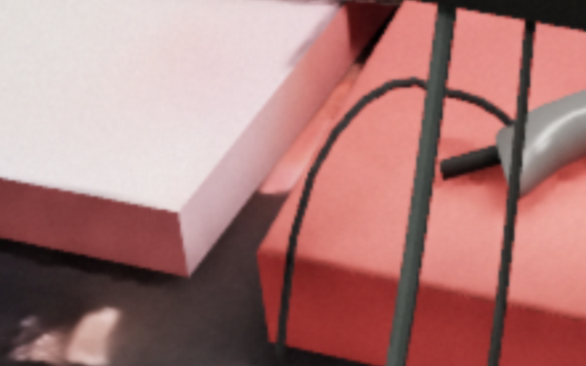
Q1. So how far away from us is the spot at pixel column 70, row 271 in this picture?
A) 7 feet B) 4 feet C) 2 feet D) 1 foot
A1. A)

Q2. What's the distance to the spot at pixel column 144, row 94 from the camera position?
A) 14 feet B) 7 feet
A2. B)

Q3. If I'm looking through this camera, how far away is the spot at pixel column 80, row 38?
A) 5 feet B) 7 feet C) 16 feet D) 11 feet
A3. B)

Q4. Range to the spot at pixel column 452, row 91?
A) 2 feet B) 12 feet C) 7 feet D) 4 feet
A4. C)

Q5. How far does the camera sit from the spot at pixel column 181, row 43?
A) 7 feet B) 5 feet
A5. A)

Q6. Find the depth of the spot at pixel column 173, row 19.
A) 34 feet B) 74 feet C) 16 feet D) 7 feet
A6. D)

Q7. How far away does the spot at pixel column 112, row 27 sit from the point where this was shot?
A) 12 feet B) 37 feet C) 7 feet D) 22 feet
A7. C)

